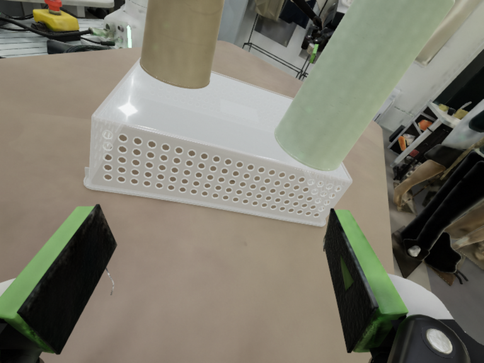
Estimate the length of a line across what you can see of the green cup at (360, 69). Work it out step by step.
Actual span ~ 7.1 cm
Endpoints: (326, 45), (391, 91)
Apparent span = sqrt((391 - 326)**2 + (91 - 45)**2) = 80 px
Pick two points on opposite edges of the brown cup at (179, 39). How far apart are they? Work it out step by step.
Actual span ~ 7.9 cm
Endpoints: (143, 35), (216, 45)
Apparent span = sqrt((216 - 143)**2 + (45 - 35)**2) = 74 px
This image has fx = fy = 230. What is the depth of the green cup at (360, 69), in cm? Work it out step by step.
Distance = focal length * actual span / apparent span = 230 * 7.1 / 80 = 20.4 cm
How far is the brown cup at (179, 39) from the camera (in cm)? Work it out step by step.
Distance = focal length * actual span / apparent span = 230 * 7.9 / 74 = 24.6 cm
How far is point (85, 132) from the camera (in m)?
0.282
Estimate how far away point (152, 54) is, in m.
0.256
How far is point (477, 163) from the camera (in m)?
1.372
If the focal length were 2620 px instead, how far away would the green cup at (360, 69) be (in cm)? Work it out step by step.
Distance = focal length * actual span / apparent span = 2620 * 7.1 / 80 = 232.5 cm
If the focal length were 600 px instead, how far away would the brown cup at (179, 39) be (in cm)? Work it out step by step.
Distance = focal length * actual span / apparent span = 600 * 7.9 / 74 = 64.1 cm
